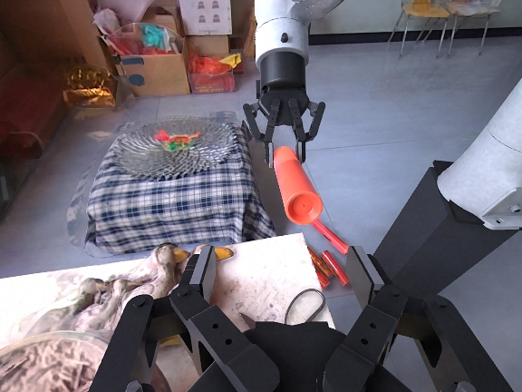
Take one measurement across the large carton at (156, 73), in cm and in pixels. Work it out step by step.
Real size: about 43.4 cm
Endpoints: (129, 82), (190, 64)
Apparent size = sqrt((190 - 129)^2 + (82 - 64)^2) = 64 px
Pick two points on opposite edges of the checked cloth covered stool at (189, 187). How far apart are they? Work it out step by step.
Real size: about 56.6 cm
Endpoints: (88, 198), (256, 180)
Apparent size = sqrt((256 - 88)^2 + (198 - 180)^2) = 169 px
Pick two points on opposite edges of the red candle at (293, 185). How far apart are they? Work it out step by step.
Real size: about 3.6 cm
Endpoints: (281, 192), (308, 178)
Apparent size = sqrt((308 - 281)^2 + (192 - 178)^2) = 30 px
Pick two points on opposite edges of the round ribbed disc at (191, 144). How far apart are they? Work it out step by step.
Real size: about 47.1 cm
Endpoints: (115, 153), (233, 140)
Apparent size = sqrt((233 - 115)^2 + (153 - 140)^2) = 119 px
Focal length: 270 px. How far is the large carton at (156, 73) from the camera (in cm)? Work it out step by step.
Distance from the camera = focal length * real size / apparent size = 270 * 43.4 / 64 = 183.1 cm
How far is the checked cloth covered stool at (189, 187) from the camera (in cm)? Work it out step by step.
Distance from the camera = focal length * real size / apparent size = 270 * 56.6 / 169 = 90.4 cm
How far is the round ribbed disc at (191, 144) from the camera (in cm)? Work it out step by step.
Distance from the camera = focal length * real size / apparent size = 270 * 47.1 / 119 = 106.9 cm
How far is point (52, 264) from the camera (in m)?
0.996
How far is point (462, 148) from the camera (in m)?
1.503
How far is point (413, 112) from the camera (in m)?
1.756
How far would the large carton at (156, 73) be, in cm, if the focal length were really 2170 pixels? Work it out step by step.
Distance from the camera = focal length * real size / apparent size = 2170 * 43.4 / 64 = 1471.5 cm
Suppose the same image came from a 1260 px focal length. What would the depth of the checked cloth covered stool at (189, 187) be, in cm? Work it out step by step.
Distance from the camera = focal length * real size / apparent size = 1260 * 56.6 / 169 = 422.0 cm
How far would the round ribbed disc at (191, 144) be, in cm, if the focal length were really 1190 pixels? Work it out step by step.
Distance from the camera = focal length * real size / apparent size = 1190 * 47.1 / 119 = 471.0 cm
